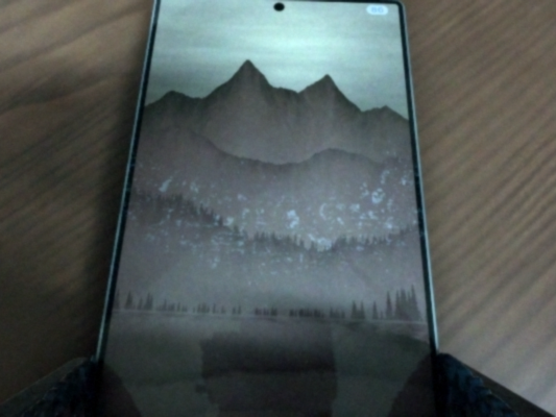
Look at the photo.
Question: Straight-line distance, pixel column 235, row 63 to pixel column 240, row 189? (Unit: mm) Just the number.
Answer: 40

Question: How far is it from pixel column 550, row 384 over to pixel column 89, row 202? (Unit: mm) Just the number.
Answer: 142

Question: How far off is pixel column 550, row 384 from whoever took this picture? (Unit: mm) Just the number.
Answer: 118

